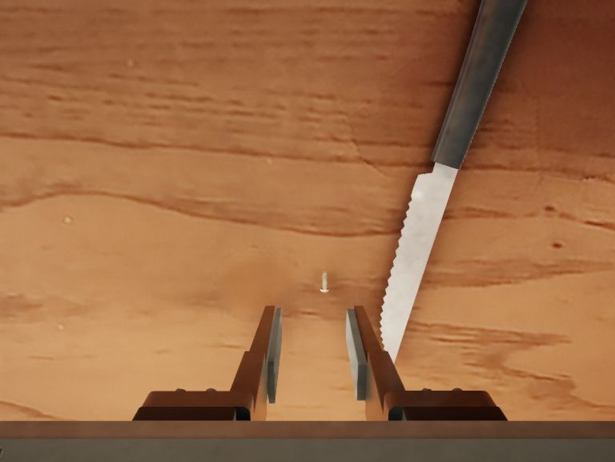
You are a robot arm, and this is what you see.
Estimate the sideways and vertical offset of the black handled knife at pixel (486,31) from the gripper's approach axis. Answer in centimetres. right 6.5, up 11.6
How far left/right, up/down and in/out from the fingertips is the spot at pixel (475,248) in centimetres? right 7.4, up 2.7, forward 2.0
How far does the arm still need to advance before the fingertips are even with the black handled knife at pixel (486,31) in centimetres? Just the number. 1.1
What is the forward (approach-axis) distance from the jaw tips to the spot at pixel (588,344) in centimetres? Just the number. 2.0
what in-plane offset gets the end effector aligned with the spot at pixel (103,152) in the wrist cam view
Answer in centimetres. left 9.0, up 7.0
